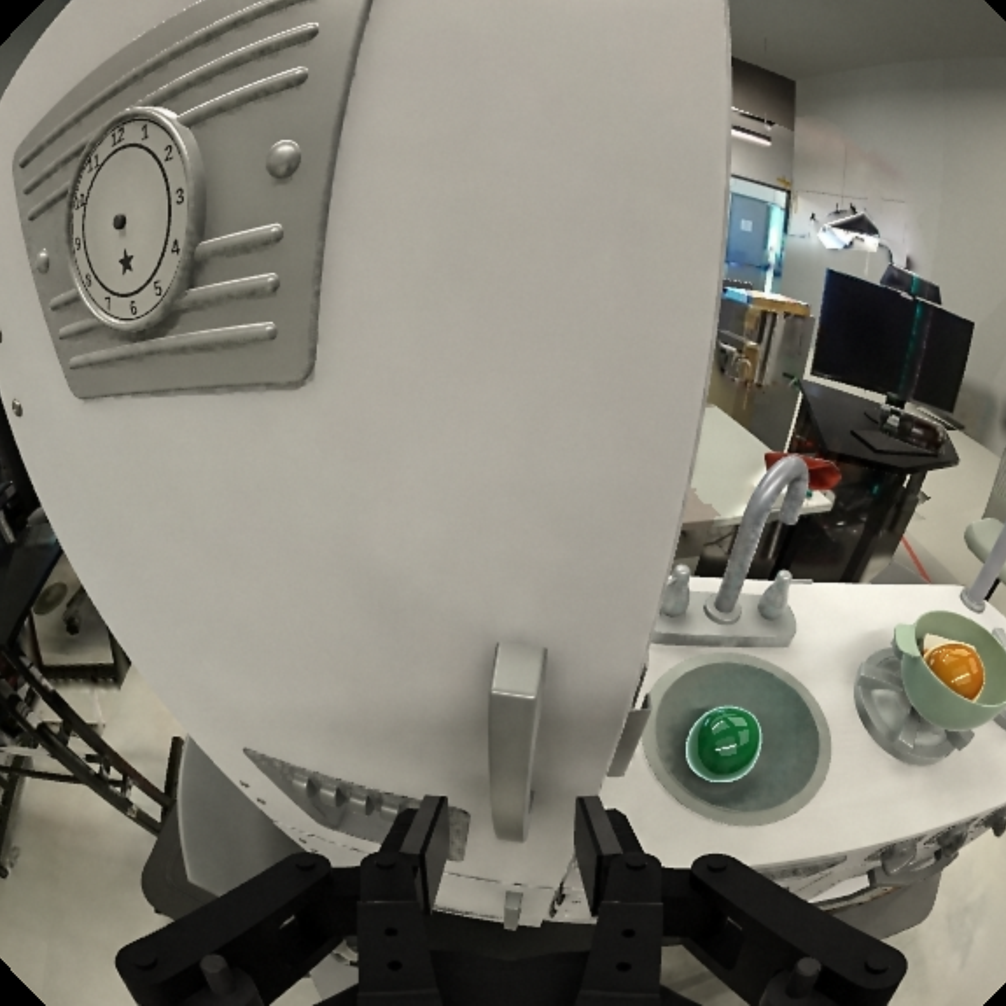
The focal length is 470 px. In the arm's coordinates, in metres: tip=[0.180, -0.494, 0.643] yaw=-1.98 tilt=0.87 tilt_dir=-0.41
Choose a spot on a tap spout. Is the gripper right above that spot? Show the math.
Tap spout: pixel (747, 534)
Going straight down, the gripper lands at: (512, 946)
Gap right in the picture ≈ 0.188 m
Gap up in the picture ≈ 0.232 m
Picture right, in the arm's axes = (cos(yaw), sin(yaw)) = (cos(-1.98), sin(-1.98)) = (-0.398, -0.917)
Picture up, in the arm's axes = (-sin(yaw), cos(yaw)) = (0.917, -0.398)
Move = gap right * picture right + gap up * picture up = 0.188 * (-0.398, -0.917) + 0.232 * (0.917, -0.398) = (0.138, -0.265) m
New position = tip + move = (0.180, -0.494) + (0.138, -0.265) = (0.318, -0.759) m
Length of the move = sqrt(0.138^2 + (-0.265)^2) = 0.299 m
Lined up (within 0.02 m)? 0.299 >= 0.02, so no
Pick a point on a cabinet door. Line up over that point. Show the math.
Cabinet door: pixel (455, 896)
Going straight down, the gripper lands at: (512, 946)
Gap right in the picture ≈ -0.057 m
Gap up in the picture ≈ 0.041 m
Picture right, in the arm's axes = (cos(yaw), sin(yaw)) = (cos(-1.98), sin(-1.98)) = (-0.398, -0.917)
Picture up, in the arm's axes = (-sin(yaw), cos(yaw)) = (0.917, -0.398)
Move = gap right * picture right + gap up * picture up = -0.057 * (-0.398, -0.917) + 0.041 * (0.917, -0.398) = (0.060, 0.036) m
New position = tip + move = (0.180, -0.494) + (0.060, 0.036) = (0.240, -0.458) m
Length of the move = sqrt(0.060^2 + 0.036^2) = 0.070 m
Lined up before moving (within 0.02 m)? 0.070 >= 0.02, so no
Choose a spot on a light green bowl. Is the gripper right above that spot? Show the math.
Light green bowl: pixel (915, 670)
Going straight down, the gripper lands at: (512, 946)
Gap right in the picture ≈ 0.314 m
Gap up in the picture ≈ 0.100 m
Picture right, in the arm's axes = (cos(yaw), sin(yaw)) = (cos(-1.98), sin(-1.98)) = (-0.398, -0.917)
Picture up, in the arm's axes = (-sin(yaw), cos(yaw)) = (0.917, -0.398)
Move = gap right * picture right + gap up * picture up = 0.314 * (-0.398, -0.917) + 0.100 * (0.917, -0.398) = (-0.033, -0.328) m
New position = tip + move = (0.180, -0.494) + (-0.033, -0.328) = (0.147, -0.822) m
Length of the move = sqrt((-0.033)^2 + (-0.328)^2) = 0.330 m
Lined up (within 0.02 m)? 0.330 >= 0.02, so no
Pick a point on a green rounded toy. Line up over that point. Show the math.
Green rounded toy: pixel (714, 751)
Going straight down, the gripper lands at: (512, 946)
Gap right in the picture ≈ 0.156 m
Gap up in the picture ≈ 0.109 m
Picture right, in the arm's axes = (cos(yaw), sin(yaw)) = (cos(-1.98), sin(-1.98)) = (-0.398, -0.917)
Picture up, in the arm's axes = (-sin(yaw), cos(yaw)) = (0.917, -0.398)
Move = gap right * picture right + gap up * picture up = 0.156 * (-0.398, -0.917) + 0.109 * (0.917, -0.398) = (0.038, -0.186) m
New position = tip + move = (0.180, -0.494) + (0.038, -0.186) = (0.218, -0.680) m
Length of the move = sqrt(0.038^2 + (-0.186)^2) = 0.190 m
Lined up before moving (within 0.02 m)? 0.190 >= 0.02, so no
